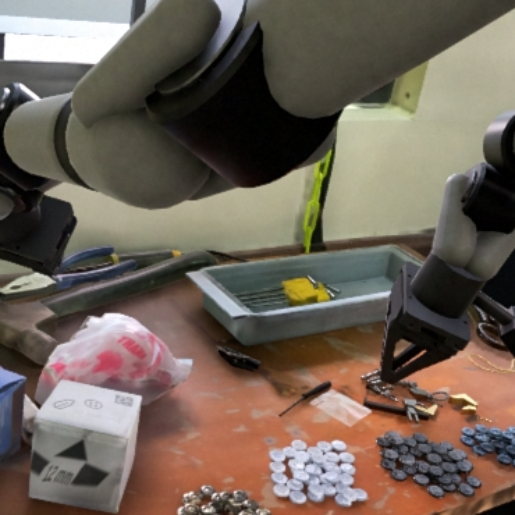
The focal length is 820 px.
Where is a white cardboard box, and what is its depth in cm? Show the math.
Location: (61, 464)
Endpoints: (70, 505), (94, 385)
Span in pixels = sqrt((94 - 70)**2 + (505 - 385)**2) = 122 px
True span ~ 9.5 cm
Distance = focal length * true span / span in pixels = 820 * 9.5 / 122 = 63.9 cm
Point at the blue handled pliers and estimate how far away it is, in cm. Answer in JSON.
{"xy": [38, 288], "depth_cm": 87.2}
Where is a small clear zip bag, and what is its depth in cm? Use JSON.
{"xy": [347, 408], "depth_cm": 82.3}
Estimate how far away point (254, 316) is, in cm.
88.2
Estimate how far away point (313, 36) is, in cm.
34.5
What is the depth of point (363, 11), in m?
0.331
